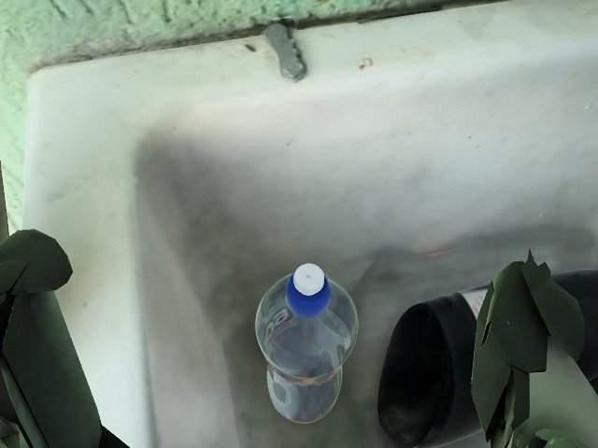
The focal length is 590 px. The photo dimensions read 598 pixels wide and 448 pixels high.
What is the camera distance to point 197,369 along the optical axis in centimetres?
33.9

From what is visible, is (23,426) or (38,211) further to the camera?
(38,211)

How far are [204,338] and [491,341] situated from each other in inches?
12.05

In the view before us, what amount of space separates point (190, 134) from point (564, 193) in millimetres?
296

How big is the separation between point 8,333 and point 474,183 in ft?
1.186

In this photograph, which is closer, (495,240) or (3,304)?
(3,304)

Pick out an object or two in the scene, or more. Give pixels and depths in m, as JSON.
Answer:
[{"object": "clear bottle", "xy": [309, 391], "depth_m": 0.404}]

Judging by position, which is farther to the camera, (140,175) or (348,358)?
(348,358)

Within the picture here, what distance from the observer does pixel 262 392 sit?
49.8 centimetres

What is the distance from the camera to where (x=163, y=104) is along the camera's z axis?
28.8 centimetres

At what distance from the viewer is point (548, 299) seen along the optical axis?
107 mm

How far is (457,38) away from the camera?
314 millimetres

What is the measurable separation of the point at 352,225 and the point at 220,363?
149 millimetres

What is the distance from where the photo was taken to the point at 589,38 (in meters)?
0.317

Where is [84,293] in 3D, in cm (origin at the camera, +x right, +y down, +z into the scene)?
(-8.6, 2.8, 23.5)

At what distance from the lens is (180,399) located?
272 mm

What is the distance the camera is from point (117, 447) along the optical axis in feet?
0.400

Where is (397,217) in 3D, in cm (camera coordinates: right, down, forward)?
(7.0, -0.5, 41.9)
